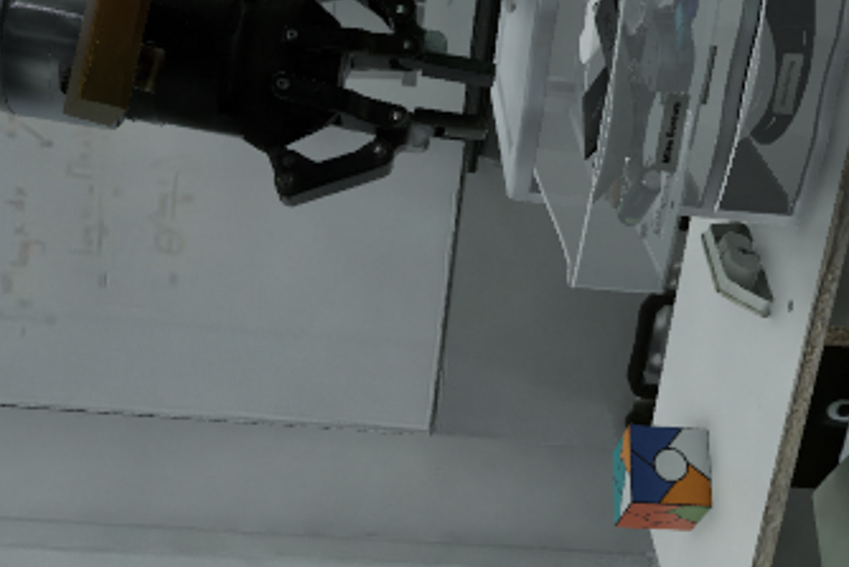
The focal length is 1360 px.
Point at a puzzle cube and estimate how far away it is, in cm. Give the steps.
Position in the image: (664, 458)
Edge pixels: (662, 427), (662, 528)
Span in the image = 528 − 427 = 101 px
Actual span ≈ 7.4 cm
Depth = focal length × actual span ÷ span in the image = 1360 × 7.4 ÷ 101 = 99.6 cm
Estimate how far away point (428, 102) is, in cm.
184.1
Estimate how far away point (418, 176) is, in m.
1.923
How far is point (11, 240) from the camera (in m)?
1.917
